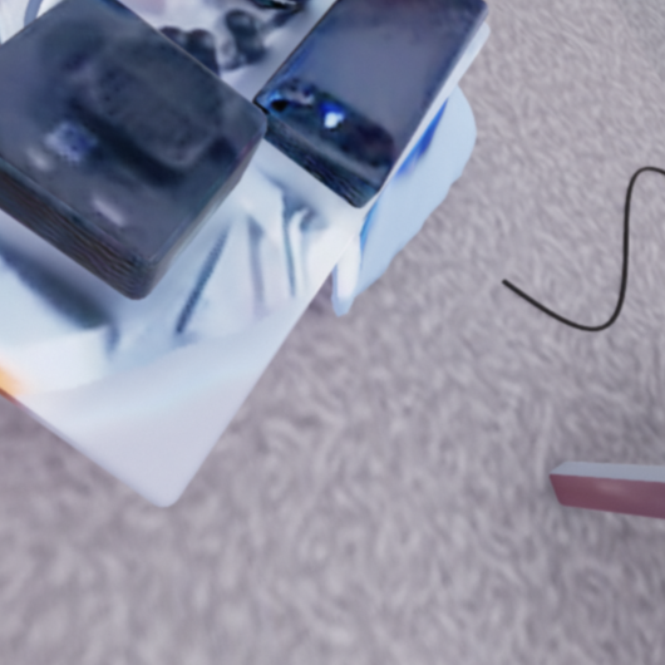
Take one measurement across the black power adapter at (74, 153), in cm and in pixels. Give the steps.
Real span: about 7.5 cm
Opposite edges: (21, 223), (165, 35)
Span in pixels = sqrt((165 - 21)^2 + (223 - 35)^2) = 237 px
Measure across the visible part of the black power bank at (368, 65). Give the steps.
Real span: about 6.3 cm
Opposite edges: (316, 23), (427, 112)
Span in pixels = sqrt((427 - 316)^2 + (112 - 23)^2) = 142 px
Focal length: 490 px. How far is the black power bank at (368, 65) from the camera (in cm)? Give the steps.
Depth = focal length * real span / span in pixels = 490 * 6.3 / 142 = 21.7 cm
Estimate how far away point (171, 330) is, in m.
0.179
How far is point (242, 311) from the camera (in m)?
0.191
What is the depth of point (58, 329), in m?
0.166
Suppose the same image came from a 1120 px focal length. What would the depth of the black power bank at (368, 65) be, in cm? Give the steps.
Depth = focal length * real span / span in pixels = 1120 * 6.3 / 142 = 49.7 cm
